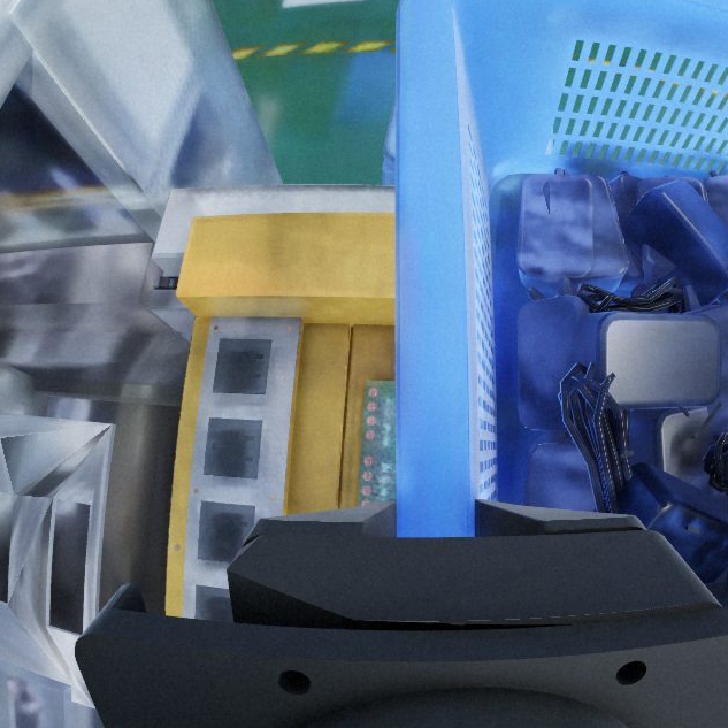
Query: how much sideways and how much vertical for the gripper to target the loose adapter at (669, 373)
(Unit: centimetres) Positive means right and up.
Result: +9.3, +3.7
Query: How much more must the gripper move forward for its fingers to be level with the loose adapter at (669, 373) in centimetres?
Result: 4.5
